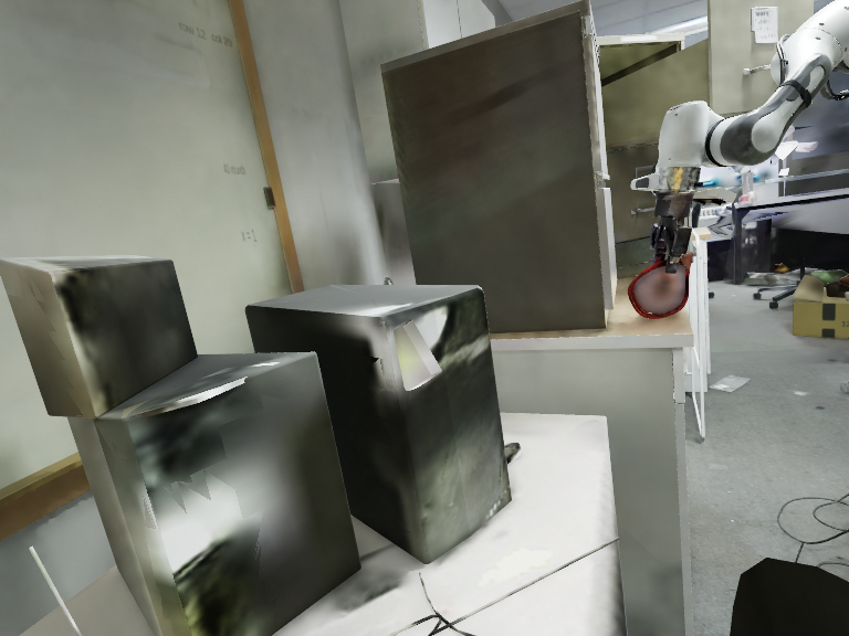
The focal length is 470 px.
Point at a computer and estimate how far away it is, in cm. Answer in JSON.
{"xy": [184, 487], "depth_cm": 51.0}
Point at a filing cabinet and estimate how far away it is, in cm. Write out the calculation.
Position in the image: (498, 97)
Opposite edges: (485, 31), (533, 331)
Span in the image = √((533 − 485)² + (331 − 31)²) = 304 px
Real span ≈ 67.8 cm
Distance = focal length × real span ÷ span in the image = 470 × 67.8 ÷ 304 = 104.8 cm
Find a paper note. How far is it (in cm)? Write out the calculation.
Position in the image: (765, 32)
Opposite edges: (764, 9), (766, 42)
Span in the image = √((766 − 764)² + (42 − 9)²) = 33 px
Real span ≈ 7.8 cm
Distance = focal length × real span ÷ span in the image = 470 × 7.8 ÷ 33 = 111.1 cm
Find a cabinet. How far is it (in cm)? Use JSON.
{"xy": [682, 455], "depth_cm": 103.5}
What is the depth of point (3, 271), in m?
0.478
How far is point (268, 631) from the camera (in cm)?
58.4
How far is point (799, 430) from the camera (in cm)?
216.1
